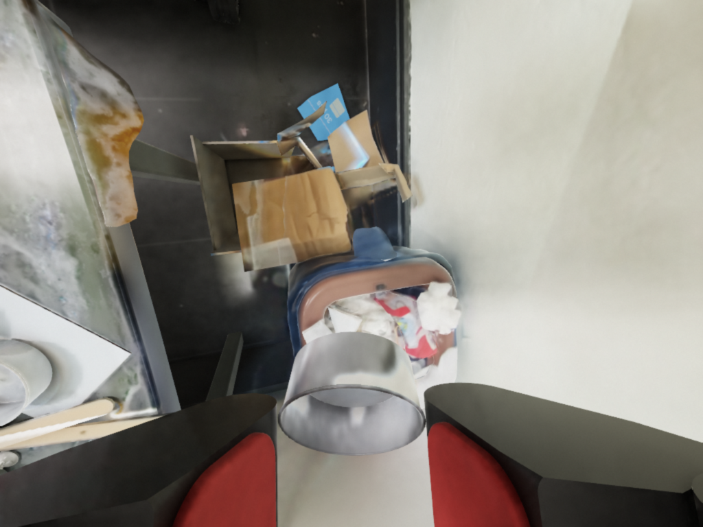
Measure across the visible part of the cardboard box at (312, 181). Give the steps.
Physical span: about 29.5 cm
Edges: (205, 209), (388, 163)
Span in pixels = sqrt((388 - 205)^2 + (209 - 163)^2) = 189 px
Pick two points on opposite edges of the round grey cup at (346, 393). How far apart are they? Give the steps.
Physical span: about 3.6 cm
Edges: (286, 393), (417, 393)
Span in pixels = 417 - 286 = 131 px
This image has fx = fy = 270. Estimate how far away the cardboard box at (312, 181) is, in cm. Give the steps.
Distance = focal length * physical span / span in pixels = 270 * 29.5 / 189 = 42.1 cm
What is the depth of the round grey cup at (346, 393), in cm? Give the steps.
Distance = focal length * physical span / span in pixels = 270 * 3.6 / 131 = 7.4 cm
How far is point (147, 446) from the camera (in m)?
0.056
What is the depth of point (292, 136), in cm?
45.1
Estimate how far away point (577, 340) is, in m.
0.266
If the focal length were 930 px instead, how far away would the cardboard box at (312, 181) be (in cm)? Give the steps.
Distance = focal length * physical span / span in pixels = 930 * 29.5 / 189 = 145.2 cm
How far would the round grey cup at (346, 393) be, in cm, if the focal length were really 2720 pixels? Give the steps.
Distance = focal length * physical span / span in pixels = 2720 * 3.6 / 131 = 74.7 cm
